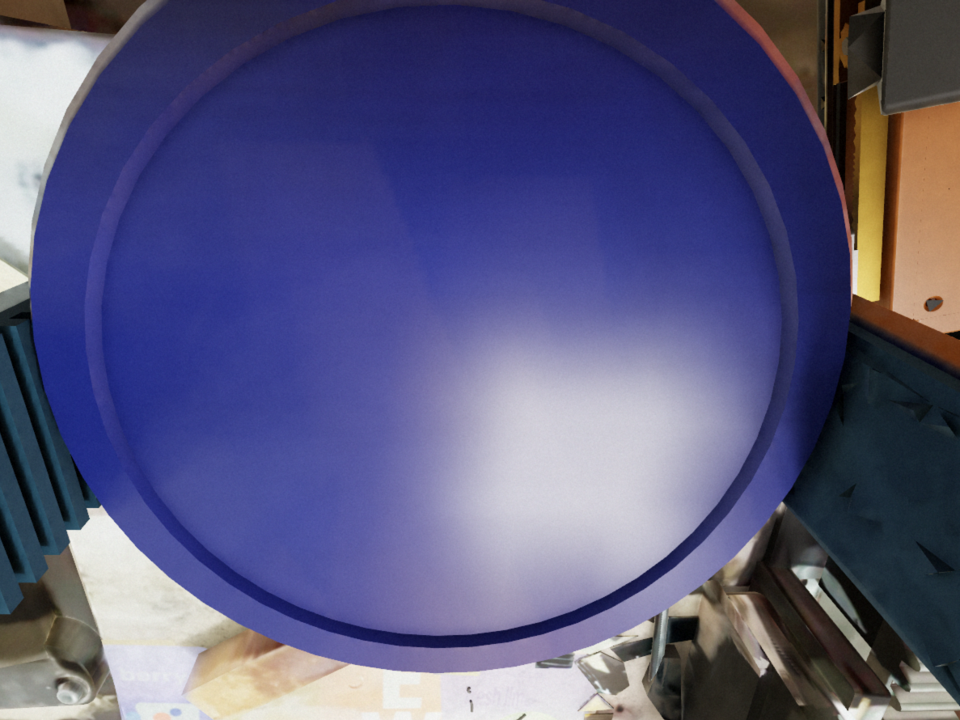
Work out how far left or right the long dark rod near <660, 670> is from the claw. Measure in centimeters. Round it.
16 to the right
Work out how far left or right the grey reflective shard near <598, 662> is from the claw. Measure in centimeters. Round it.
12 to the right
How far should I advance the hand so its fingertips are level with the grey reflective shard near <598, 662> (centimeters)? Round it. Digits only.
24
If the end effector travels 10 centimeters straight along where it's pointed, does it stop short of the long dark rod near <660, 670>?
Yep
What's the vertical misalignment between the gripper heading and the grey reflective shard near <598, 662>, seen in the wrist cam (centimeters)? Round it.
35 down
